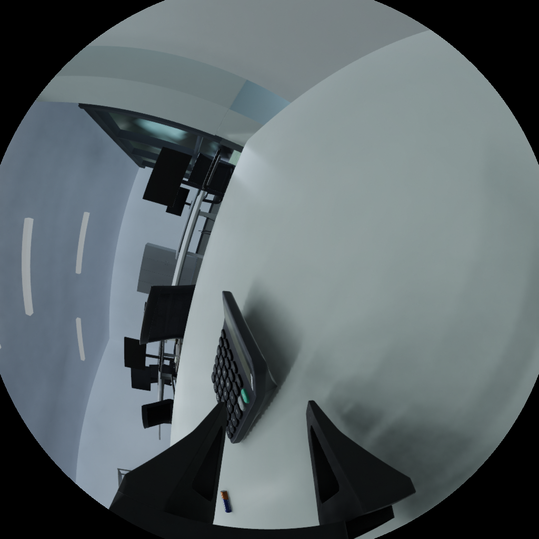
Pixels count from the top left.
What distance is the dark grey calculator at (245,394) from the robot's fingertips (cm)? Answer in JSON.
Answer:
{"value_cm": 6.1}
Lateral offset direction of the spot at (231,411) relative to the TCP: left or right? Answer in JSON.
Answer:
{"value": "left"}
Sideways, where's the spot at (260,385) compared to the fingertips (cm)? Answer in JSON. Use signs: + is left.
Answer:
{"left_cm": 0.5}
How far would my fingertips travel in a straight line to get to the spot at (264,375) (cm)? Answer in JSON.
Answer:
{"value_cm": 3.1}
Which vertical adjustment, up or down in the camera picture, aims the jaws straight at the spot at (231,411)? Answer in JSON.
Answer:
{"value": "down"}
